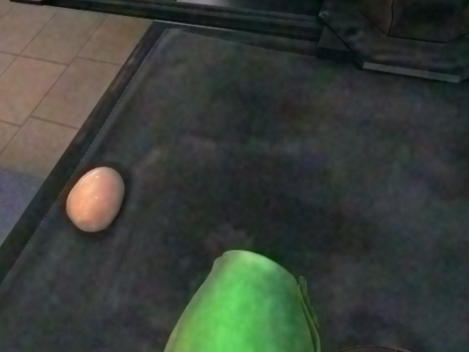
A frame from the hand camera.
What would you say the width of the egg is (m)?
approximately 0.044 meters

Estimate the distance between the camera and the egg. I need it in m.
approximately 0.307 meters

